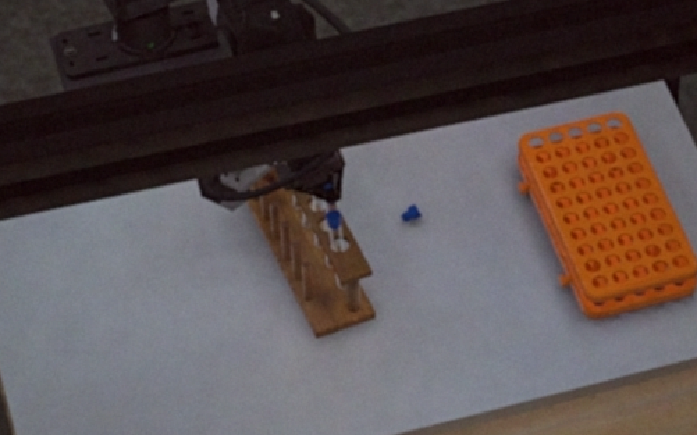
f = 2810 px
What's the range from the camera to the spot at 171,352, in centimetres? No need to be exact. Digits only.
295
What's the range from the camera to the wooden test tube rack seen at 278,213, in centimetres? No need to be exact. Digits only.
299
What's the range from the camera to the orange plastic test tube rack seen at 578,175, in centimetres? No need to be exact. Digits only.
303
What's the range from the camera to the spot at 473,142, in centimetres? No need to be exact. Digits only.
312
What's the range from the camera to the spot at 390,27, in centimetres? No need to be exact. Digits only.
136
